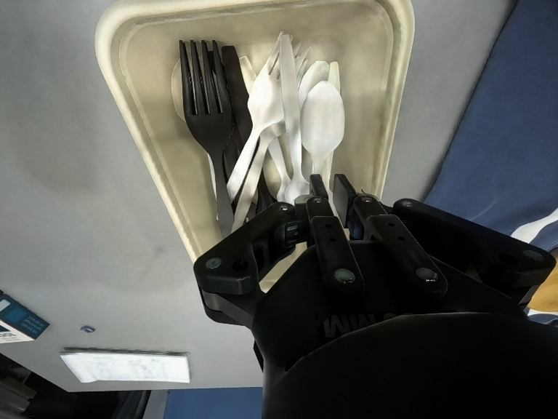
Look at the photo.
[request] If I want the fingers aimed exactly at the white plastic spoon at column 319, row 101, how do I shift them without going forward? I need it in mm.
[reply] left by 6 millimetres; up by 54 millimetres
[request] left or right to line up w/ the black plastic fork at column 216, row 138?
[reply] left
[request] Robot, is the white plastic utensil at column 275, row 129 under 91 millimetres from your finger tips?
[reply] yes
[request] sideways offset the spot at pixel column 163, row 97 vs gripper
I need it in mm.
[reply] left by 104 millimetres
[request] How much approach distance remains between the fingertips and the white plastic spoon at column 319, row 101? I need it in mm.
[reply] 19 millimetres
[request] Along the approach vector, what's the offset from the TCP to the black plastic fork at column 216, row 138? I need it in mm.
[reply] 7 millimetres
[request] Based on this wrist cam shot, is the spot at pixel column 273, row 180 left of where the TCP is now?
[reply] yes
